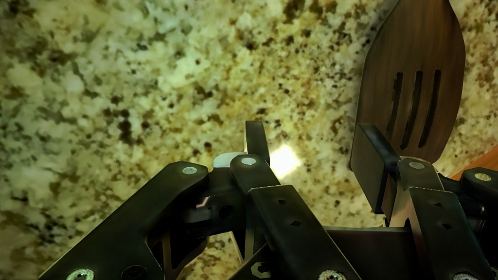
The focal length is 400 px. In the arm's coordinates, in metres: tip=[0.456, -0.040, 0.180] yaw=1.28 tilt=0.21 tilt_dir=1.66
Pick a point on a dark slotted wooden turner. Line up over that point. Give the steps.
Dark slotted wooden turner: pixel (415, 29)
Where the gripper would land: (258, 94)
Gap right in the image ≈ 0.093 m
Gap up in the image ≈ 0.044 m
Image right, in the arm's axes = (cos(yaw), sin(yaw)) = (cos(1.28), sin(1.28)) = (0.287, 0.958)
Image up, in the arm's axes = (-sin(yaw), cos(yaw)) = (-0.958, 0.287)
Move = gap right × image right + gap up × image up = 0.093 × (0.287, 0.958) + 0.044 × (-0.958, 0.287) = (-0.015, 0.102) m
Goal = tip + move = (0.456, -0.040) + (-0.015, 0.102) = (0.441, 0.062) m
Distance to move = √((-0.015)² + 0.102²) = 0.103 m
Lined up already (within 0.02 m)? 0.103 ≥ 0.02, so no
